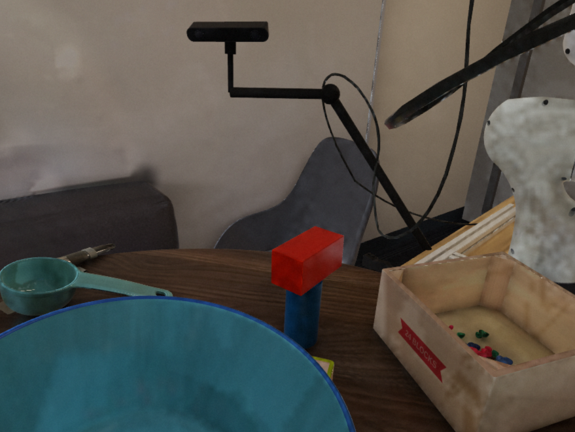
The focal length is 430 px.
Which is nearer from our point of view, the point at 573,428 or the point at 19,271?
the point at 573,428

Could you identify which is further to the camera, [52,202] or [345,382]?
[52,202]

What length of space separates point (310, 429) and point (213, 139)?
160.2 cm

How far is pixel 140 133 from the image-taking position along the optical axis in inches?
60.78

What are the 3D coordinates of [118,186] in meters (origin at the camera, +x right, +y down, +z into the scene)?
(-0.587, -0.101, 1.522)

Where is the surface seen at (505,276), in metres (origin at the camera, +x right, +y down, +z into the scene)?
(0.202, 0.056, 0.397)

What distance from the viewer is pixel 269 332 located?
0.797 feet

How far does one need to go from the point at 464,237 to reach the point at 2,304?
98.7 centimetres

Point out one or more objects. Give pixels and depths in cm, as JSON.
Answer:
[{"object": "teal measuring scoop", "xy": [52, 285], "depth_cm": 41.6}, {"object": "long-handled utensil", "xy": [87, 254], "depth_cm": 47.5}, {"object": "wooden box", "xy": [559, 349], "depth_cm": 35.2}, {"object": "red block", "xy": [290, 267], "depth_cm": 32.3}]

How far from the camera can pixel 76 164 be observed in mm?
1451

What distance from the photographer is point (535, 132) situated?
0.577 m

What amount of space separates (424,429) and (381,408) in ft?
0.103

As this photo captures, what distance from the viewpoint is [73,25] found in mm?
1310

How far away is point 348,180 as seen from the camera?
1.889 meters

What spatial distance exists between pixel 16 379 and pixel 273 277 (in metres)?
0.178

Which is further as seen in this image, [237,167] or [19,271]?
[237,167]

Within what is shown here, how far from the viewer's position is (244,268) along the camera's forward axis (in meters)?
0.479

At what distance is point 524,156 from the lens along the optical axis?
1.945 feet
